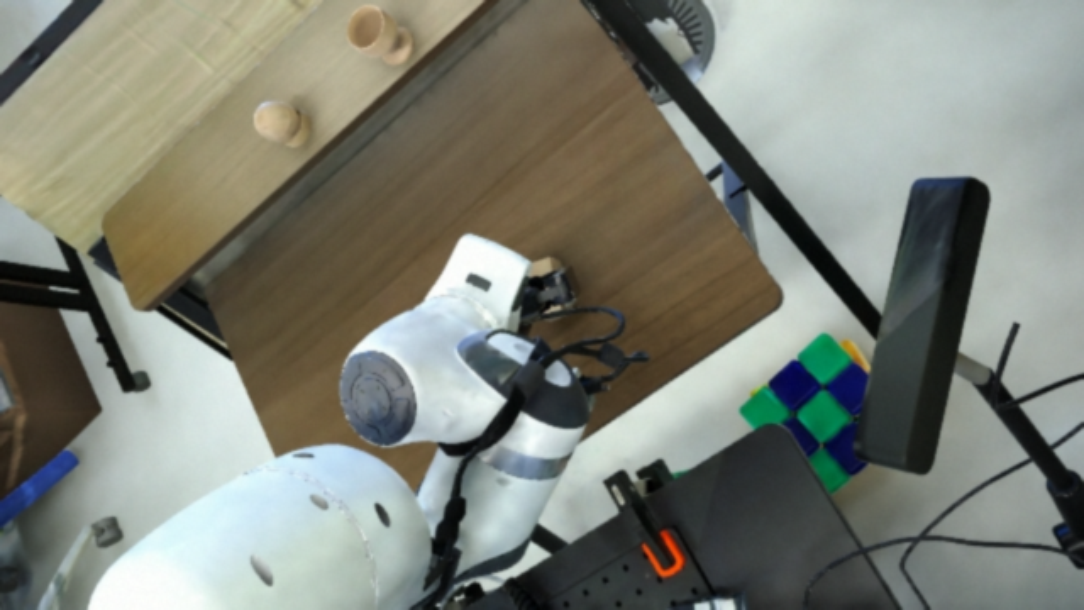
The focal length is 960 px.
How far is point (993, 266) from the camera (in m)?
1.491
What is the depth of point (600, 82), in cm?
104.4
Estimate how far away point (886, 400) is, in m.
0.552
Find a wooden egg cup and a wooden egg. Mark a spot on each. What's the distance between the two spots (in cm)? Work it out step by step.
Wooden egg cup: pixel (378, 27), depth ≈ 98.9 cm
Wooden egg: pixel (276, 121), depth ≈ 100.9 cm
Gap across the image ≈ 14.4 cm
Depth gap = 100.9 - 98.9 = 2.0 cm
Distance = √(gap across the image² + depth gap²) = √(14.4² + 2.0²) = 14.5 cm
